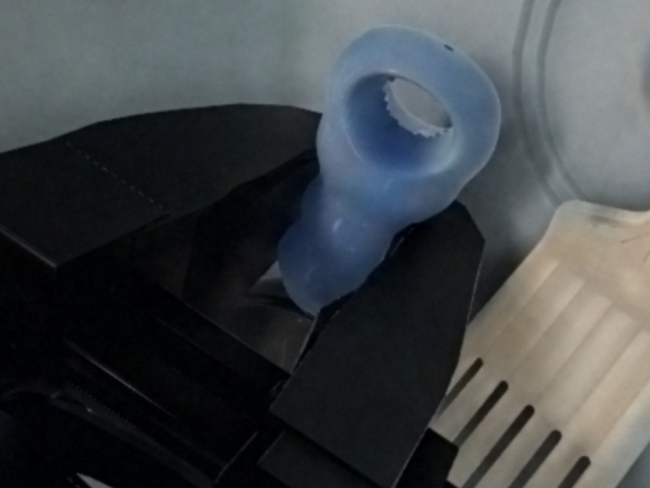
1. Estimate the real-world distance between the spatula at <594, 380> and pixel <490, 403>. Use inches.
1.3 inches.
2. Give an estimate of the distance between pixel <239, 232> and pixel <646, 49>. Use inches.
2.5 inches.
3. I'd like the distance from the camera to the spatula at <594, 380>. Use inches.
2.8 inches.
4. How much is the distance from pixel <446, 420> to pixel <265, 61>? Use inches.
3.1 inches.
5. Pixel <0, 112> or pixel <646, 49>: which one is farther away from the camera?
Pixel <0, 112>.
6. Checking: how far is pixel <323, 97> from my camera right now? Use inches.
4.5 inches.
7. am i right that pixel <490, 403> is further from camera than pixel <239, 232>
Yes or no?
Yes.
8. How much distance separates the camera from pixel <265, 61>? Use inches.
4.3 inches.
